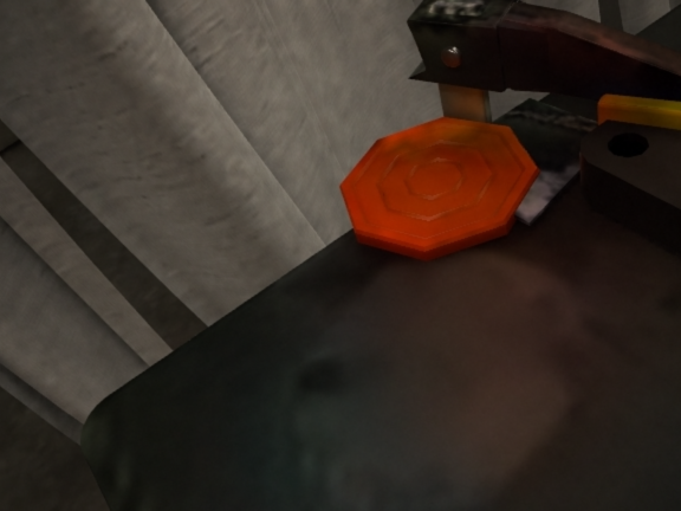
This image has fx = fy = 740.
Q: Which of these is closer to the viewer: the spot at (331, 403) or the octagonal orange lid at (409, 212)?
A: the spot at (331, 403)
Q: What's the z-distance of the spot at (547, 373) from the camera?
A: 198 mm
Q: Find the real distance, not the image one, between the spot at (488, 26) and the octagonal orange lid at (409, 212).
A: 63 mm
Q: Range to the spot at (402, 248)?
A: 238 mm
Q: What is the distance between the camera and the spot at (640, 258)?
A: 216 mm
Q: camera to the spot at (486, 237) distance pls
A: 233 mm
Q: Which would the camera see as farther away: the spot at (529, 431) or the spot at (488, 26)?
A: the spot at (488, 26)
